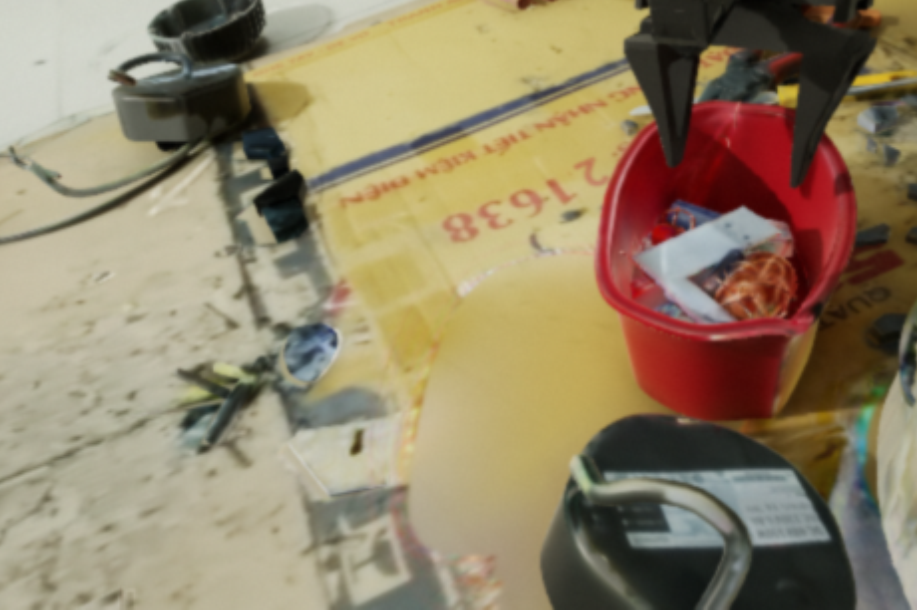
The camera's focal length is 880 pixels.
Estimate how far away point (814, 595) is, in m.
0.337
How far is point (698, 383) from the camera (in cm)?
43.9
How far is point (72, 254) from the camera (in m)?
0.733
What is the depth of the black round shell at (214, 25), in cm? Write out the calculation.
True size: about 12.2 cm
Endpoints: (153, 41), (265, 13)
Apparent size = sqrt((265 - 153)^2 + (41 - 13)^2) = 115 px
Depth = focal length * true size / apparent size = 880 * 12.2 / 115 = 93.4 cm
